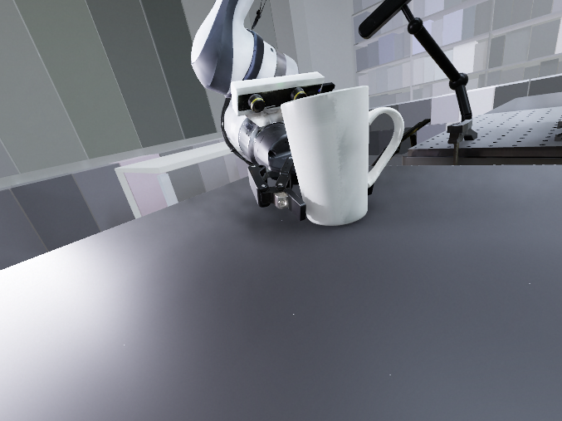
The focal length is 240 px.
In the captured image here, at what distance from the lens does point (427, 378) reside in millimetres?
103

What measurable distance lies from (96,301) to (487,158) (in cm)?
57.3

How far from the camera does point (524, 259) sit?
0.507 feet

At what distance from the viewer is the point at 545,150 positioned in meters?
0.35

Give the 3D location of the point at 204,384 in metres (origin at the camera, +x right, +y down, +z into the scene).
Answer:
(-0.038, 0.086, 0.119)

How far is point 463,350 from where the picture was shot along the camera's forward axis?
0.11m

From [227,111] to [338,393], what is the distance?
45.0cm

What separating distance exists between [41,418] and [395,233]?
25.3 cm

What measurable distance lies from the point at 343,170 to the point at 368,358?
15.2 cm

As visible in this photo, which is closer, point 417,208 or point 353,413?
point 353,413

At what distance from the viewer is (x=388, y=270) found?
17.0 cm

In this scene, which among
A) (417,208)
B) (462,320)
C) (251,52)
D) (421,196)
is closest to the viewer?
(462,320)

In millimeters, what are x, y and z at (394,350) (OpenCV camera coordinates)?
(55, 68, 117)

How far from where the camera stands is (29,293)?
23.9 centimetres

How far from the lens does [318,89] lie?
339 millimetres

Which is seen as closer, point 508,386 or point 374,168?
point 508,386

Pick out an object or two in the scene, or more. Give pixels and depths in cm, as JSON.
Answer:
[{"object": "white mug", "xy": [320, 119], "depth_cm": 20.2}]

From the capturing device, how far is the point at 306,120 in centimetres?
20.7
